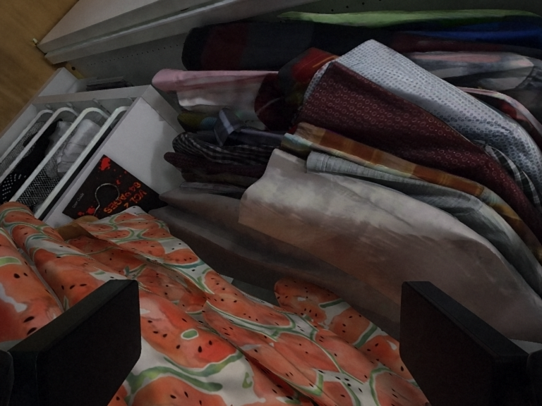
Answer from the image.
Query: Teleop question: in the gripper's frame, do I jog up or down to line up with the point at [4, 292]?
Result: For pointing at the point at [4, 292], the required vertical shift in the gripper's own frame is down.
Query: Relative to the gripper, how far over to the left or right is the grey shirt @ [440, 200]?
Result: About 18.8cm to the right, I think.
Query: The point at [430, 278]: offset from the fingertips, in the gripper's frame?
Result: In the end effector's own frame, reaching the point at [430, 278] takes a move of 18.6cm to the right, 8.9cm down and 29.3cm forward.
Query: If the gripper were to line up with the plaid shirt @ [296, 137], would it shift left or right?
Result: Confirmed: right.
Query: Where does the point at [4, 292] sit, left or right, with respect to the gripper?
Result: Going by the photo, left.
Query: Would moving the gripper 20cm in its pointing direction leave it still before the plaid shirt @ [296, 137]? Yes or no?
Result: yes
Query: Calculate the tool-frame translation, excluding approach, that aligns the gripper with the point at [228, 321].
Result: The sideways and vertical offset from the gripper's axis to the point at [228, 321] is 4.7cm to the left and 13.0cm down.
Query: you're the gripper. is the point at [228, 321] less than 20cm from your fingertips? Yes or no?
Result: no
